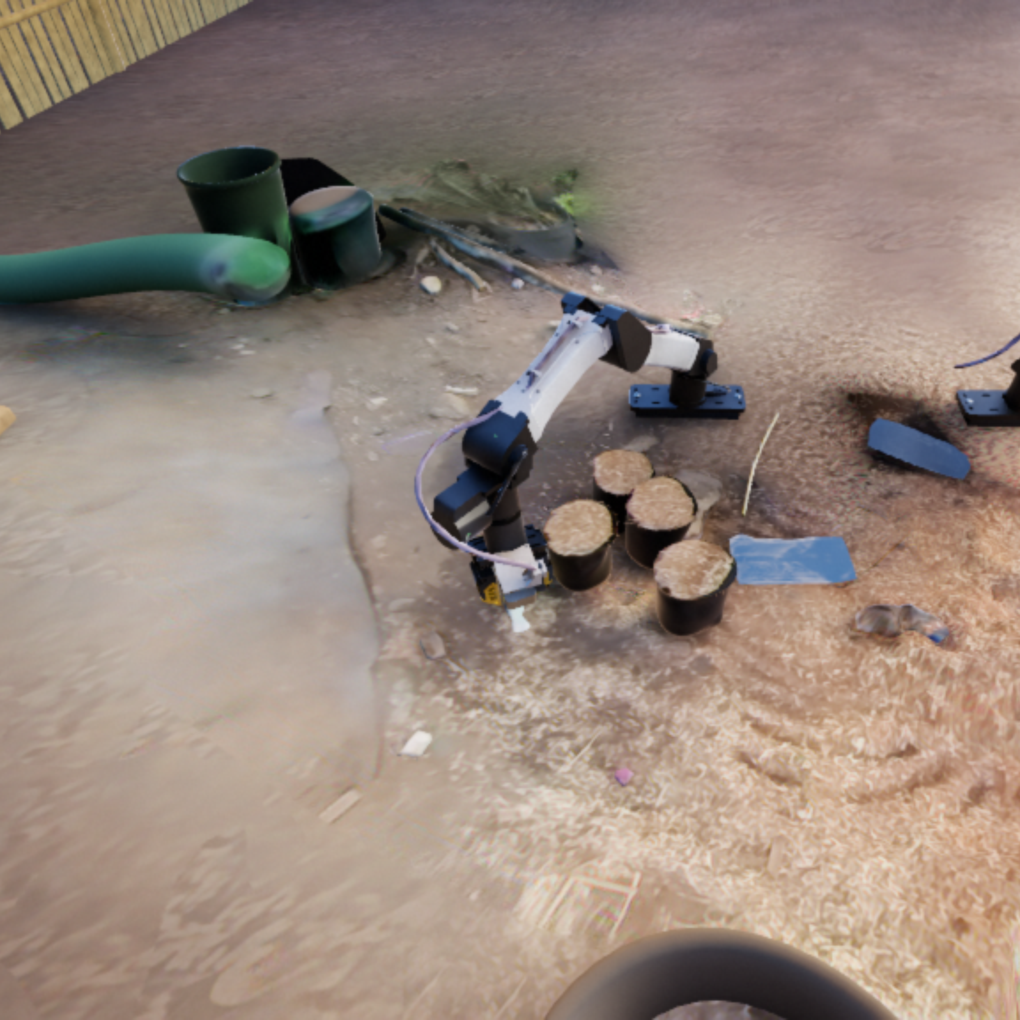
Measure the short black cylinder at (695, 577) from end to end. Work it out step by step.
Actual span ≈ 12.5 cm
Opposite edges: (695, 540), (695, 633)
Span in pixels = 633 - 540 = 93 px
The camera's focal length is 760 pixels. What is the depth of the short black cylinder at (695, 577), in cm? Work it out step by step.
Distance from the camera = focal length * actual span / span in pixels = 760 * 12.5 / 93 = 102.2 cm
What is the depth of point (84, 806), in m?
0.920
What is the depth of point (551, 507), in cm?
123.6
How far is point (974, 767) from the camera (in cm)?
87.3
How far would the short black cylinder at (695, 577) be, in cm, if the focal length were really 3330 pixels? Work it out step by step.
Distance from the camera = focal length * actual span / span in pixels = 3330 * 12.5 / 93 = 447.6 cm
